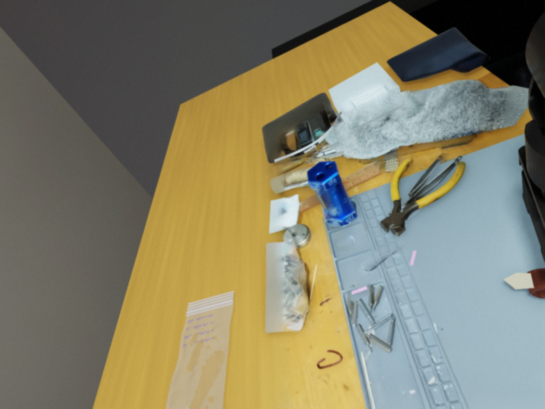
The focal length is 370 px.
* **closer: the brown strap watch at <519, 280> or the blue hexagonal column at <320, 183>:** the brown strap watch
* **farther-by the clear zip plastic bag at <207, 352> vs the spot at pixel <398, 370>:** 85 mm
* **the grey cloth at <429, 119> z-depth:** 513 mm
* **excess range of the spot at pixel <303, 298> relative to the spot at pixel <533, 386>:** 131 mm
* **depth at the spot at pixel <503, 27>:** 1608 mm
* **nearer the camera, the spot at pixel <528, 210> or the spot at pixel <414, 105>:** the spot at pixel <528, 210>
